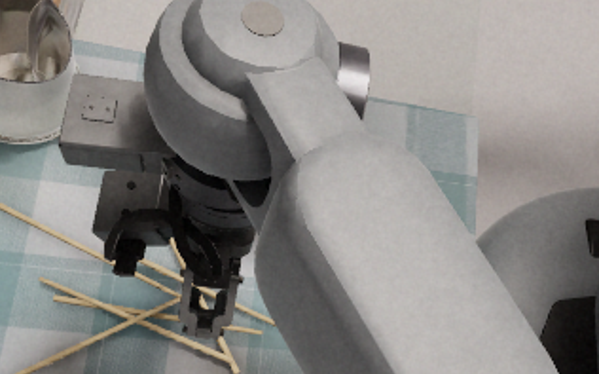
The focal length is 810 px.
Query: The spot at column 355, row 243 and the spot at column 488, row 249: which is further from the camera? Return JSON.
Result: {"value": "spot at column 488, row 249"}
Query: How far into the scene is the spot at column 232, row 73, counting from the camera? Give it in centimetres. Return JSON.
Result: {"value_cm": 36.0}
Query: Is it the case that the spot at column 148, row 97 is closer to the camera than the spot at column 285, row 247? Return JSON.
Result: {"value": false}
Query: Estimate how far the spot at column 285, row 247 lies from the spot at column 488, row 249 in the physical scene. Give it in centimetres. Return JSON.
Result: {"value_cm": 81.1}
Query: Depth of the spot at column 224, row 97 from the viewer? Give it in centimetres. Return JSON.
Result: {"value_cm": 36.7}
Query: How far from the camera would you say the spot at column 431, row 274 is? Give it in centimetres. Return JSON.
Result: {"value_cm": 32.3}
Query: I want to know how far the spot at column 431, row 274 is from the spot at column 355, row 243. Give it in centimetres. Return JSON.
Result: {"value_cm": 3.3}
